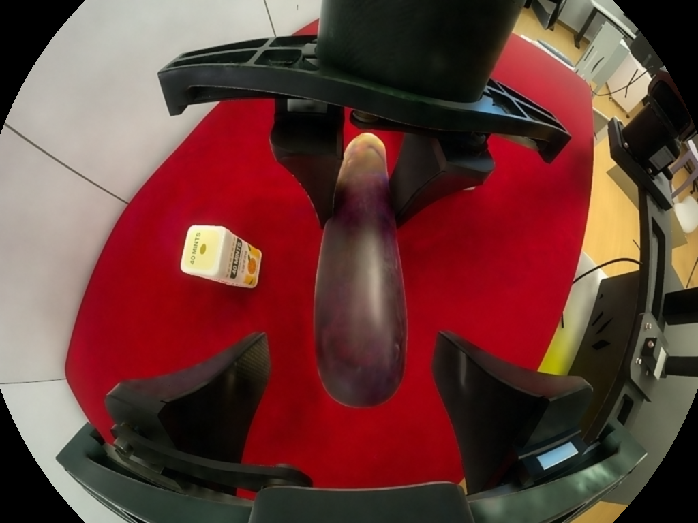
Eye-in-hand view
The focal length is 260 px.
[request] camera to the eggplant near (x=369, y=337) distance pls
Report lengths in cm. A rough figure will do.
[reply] Roughly 10 centimetres
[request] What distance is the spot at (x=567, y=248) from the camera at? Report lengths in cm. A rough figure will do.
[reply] Roughly 25 centimetres
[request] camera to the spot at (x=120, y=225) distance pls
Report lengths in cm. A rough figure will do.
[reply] Roughly 29 centimetres
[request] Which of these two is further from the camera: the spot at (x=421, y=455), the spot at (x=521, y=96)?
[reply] The spot at (x=421, y=455)
